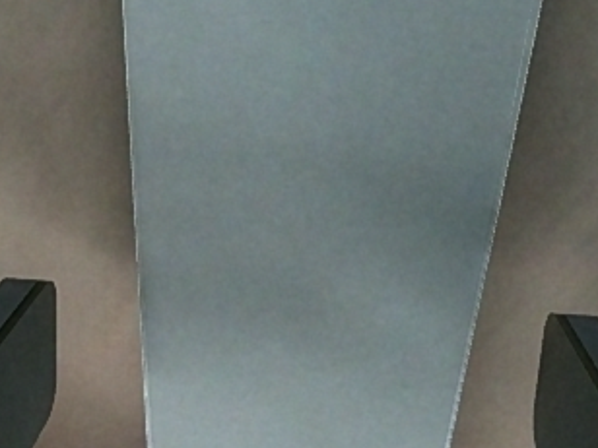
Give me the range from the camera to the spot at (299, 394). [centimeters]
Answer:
15.7 centimeters
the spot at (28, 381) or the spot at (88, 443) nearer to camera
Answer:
the spot at (28, 381)
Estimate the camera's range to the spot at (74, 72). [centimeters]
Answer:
15.3 centimeters
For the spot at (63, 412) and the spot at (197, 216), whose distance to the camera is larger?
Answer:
the spot at (63, 412)
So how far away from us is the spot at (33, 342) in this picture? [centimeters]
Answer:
14.0 centimeters
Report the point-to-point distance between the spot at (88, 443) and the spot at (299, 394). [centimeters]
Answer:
6.9 centimeters
